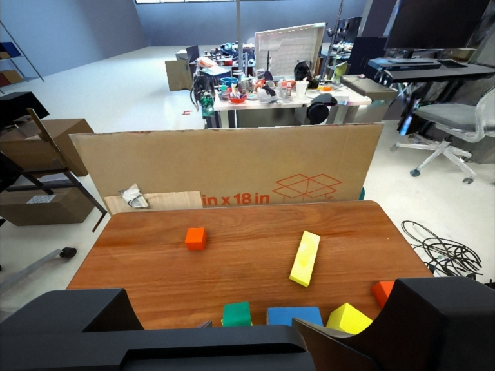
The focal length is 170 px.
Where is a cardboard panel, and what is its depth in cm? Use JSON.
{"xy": [136, 159], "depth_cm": 35.4}
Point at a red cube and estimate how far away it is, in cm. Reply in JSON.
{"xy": [193, 241], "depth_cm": 29.9}
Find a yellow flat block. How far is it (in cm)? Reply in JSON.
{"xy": [307, 240], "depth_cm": 31.3}
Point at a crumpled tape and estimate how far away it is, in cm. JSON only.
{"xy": [133, 199], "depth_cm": 39.1}
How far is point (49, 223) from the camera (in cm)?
124.4
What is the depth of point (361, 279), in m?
0.28
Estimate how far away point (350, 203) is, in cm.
39.3
